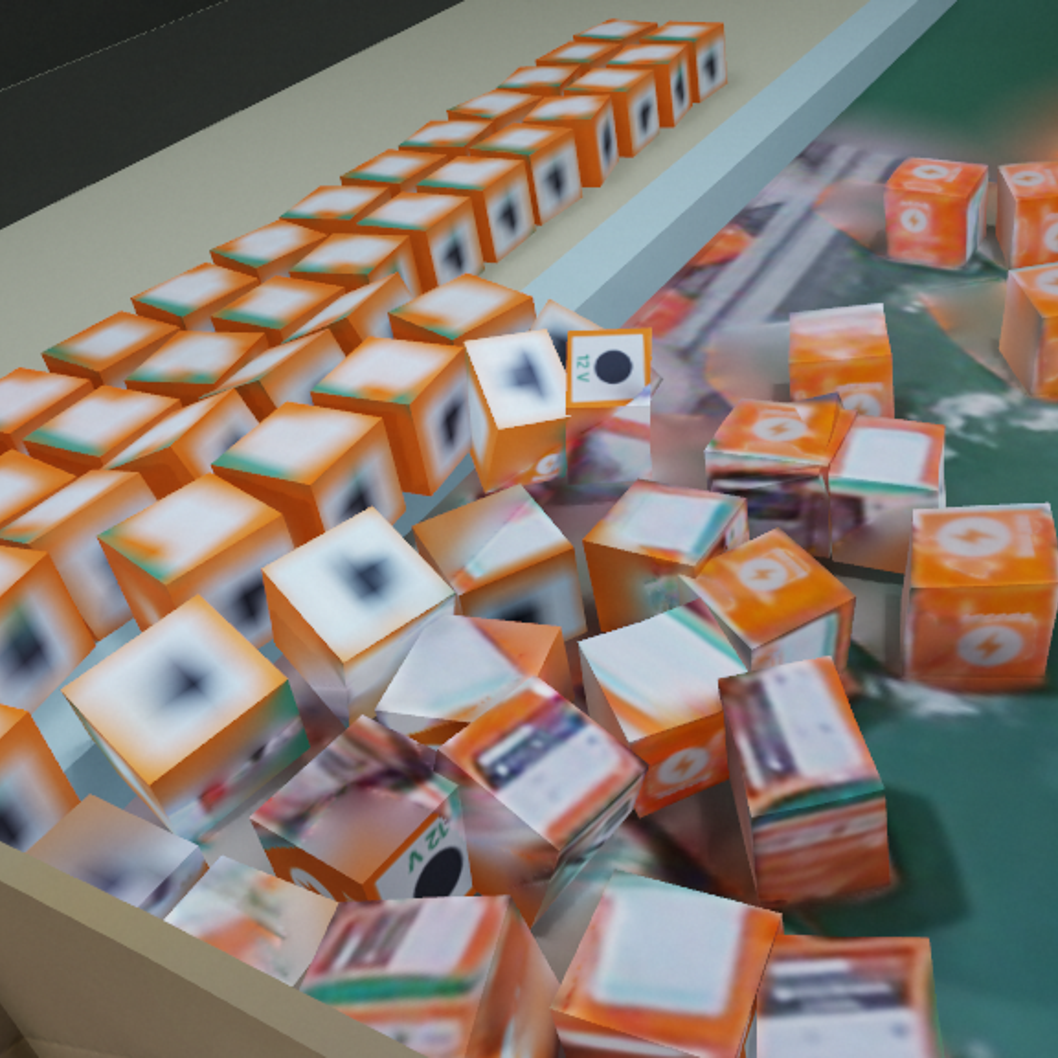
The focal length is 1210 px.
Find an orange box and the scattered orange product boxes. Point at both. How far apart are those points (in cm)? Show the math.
Orange box: pixel (783, 750), depth ≈ 34.2 cm
Scattered orange product boxes: pixel (469, 656), depth ≈ 39.0 cm
Offset in the image plane ≈ 9.8 cm
Depth offset = 39.0 - 34.2 = 4.8 cm
Total distance = √(offset in the image plane² + depth offset²) = √(9.8² + 4.8²) = 10.9 cm
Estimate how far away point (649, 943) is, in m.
0.298
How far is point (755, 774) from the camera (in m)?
0.337
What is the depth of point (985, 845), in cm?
36.4
